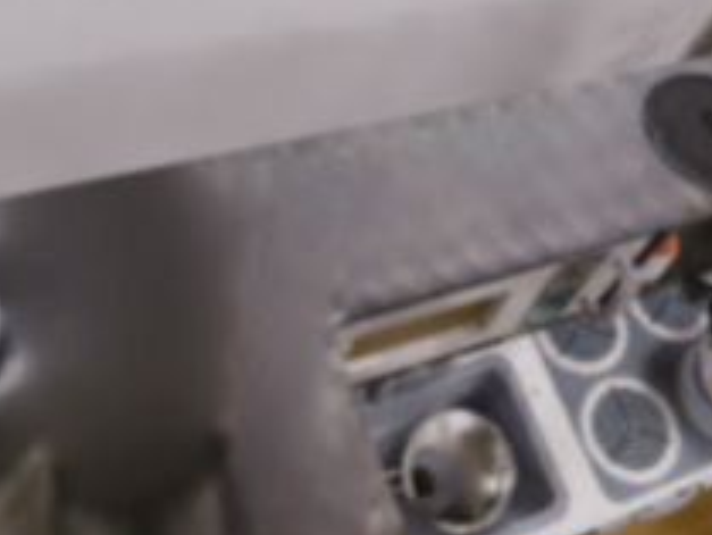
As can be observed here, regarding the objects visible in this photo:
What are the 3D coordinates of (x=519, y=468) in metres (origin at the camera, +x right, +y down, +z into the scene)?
(0.187, 0.220, 0.981)

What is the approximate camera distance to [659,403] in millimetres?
982

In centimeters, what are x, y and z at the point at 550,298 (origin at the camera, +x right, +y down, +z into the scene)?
(16.4, 2.5, 71.2)

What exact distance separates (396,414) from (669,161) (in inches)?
17.67

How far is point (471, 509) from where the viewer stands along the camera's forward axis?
0.98 m

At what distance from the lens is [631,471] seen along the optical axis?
944 millimetres

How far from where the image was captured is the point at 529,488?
0.97 meters

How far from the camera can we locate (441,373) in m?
0.97

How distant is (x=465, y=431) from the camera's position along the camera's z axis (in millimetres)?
1011

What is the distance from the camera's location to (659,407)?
38.61 inches

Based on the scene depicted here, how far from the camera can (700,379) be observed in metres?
0.94

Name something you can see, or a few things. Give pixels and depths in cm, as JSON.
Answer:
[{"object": "toy microwave", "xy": [509, 294], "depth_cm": 66.6}]
